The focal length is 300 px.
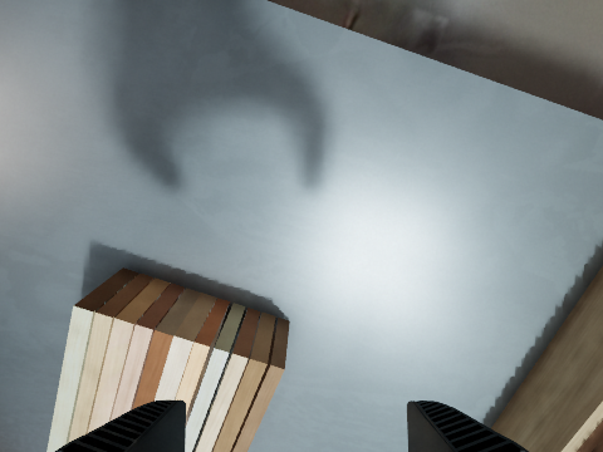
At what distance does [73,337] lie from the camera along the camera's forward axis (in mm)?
232

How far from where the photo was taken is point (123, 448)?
0.09 meters

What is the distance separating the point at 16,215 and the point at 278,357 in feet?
0.85

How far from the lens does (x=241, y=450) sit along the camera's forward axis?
268mm

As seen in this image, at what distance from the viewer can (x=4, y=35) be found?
222 millimetres

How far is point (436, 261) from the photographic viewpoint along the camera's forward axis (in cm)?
27.1

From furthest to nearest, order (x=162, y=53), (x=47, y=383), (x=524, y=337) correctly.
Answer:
(x=47, y=383) > (x=524, y=337) > (x=162, y=53)

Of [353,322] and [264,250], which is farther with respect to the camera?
[353,322]

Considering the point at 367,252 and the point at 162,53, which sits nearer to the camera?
the point at 162,53

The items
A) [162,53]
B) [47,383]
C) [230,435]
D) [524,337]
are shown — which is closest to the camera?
[162,53]

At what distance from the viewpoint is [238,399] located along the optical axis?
0.815 feet

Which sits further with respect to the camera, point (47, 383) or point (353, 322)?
point (47, 383)

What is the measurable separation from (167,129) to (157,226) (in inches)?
3.33

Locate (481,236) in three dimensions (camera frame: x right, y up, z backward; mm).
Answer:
(161, -10, -262)

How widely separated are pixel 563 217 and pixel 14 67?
459 mm

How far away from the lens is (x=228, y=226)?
0.872ft

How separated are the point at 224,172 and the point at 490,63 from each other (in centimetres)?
94.0

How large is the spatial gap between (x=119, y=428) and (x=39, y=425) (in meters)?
0.38

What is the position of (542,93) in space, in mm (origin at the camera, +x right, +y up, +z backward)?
(709, 390, -862)

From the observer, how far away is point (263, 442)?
1.155ft

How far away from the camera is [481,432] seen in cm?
10.0

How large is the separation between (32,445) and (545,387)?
0.57 metres

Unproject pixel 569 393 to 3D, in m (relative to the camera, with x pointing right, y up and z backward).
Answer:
(0.244, -0.153, -0.265)
